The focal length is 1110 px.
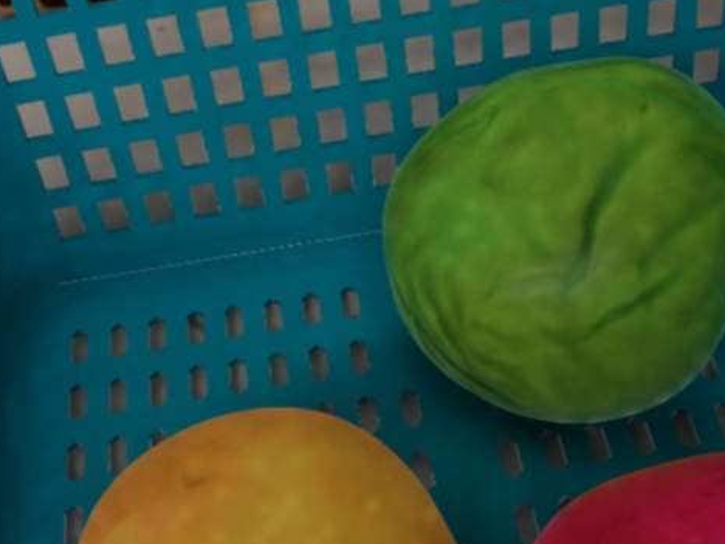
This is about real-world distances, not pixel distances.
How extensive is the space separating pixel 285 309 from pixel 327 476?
0.095 m

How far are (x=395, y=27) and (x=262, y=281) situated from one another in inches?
2.64

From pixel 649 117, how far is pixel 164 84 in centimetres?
16.1

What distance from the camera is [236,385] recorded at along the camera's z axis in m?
0.247

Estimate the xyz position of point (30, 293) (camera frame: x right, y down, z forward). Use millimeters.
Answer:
(-78, 5, 259)

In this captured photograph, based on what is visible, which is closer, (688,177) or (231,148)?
(688,177)

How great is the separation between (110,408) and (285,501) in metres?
0.096

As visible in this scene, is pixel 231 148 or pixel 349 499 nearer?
pixel 349 499

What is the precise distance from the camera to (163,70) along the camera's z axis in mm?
234

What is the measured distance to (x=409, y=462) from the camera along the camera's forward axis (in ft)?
0.745

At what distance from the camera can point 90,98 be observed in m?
0.312

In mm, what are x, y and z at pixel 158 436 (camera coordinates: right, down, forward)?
(-44, 36, 240)

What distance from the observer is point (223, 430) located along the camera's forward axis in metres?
0.172

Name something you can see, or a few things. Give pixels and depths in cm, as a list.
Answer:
- green round fruit [614, 273]: 18.7 cm

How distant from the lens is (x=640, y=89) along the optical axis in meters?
0.197

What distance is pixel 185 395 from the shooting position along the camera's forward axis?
0.242 meters

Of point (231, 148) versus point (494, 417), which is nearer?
point (494, 417)

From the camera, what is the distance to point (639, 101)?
0.195 meters
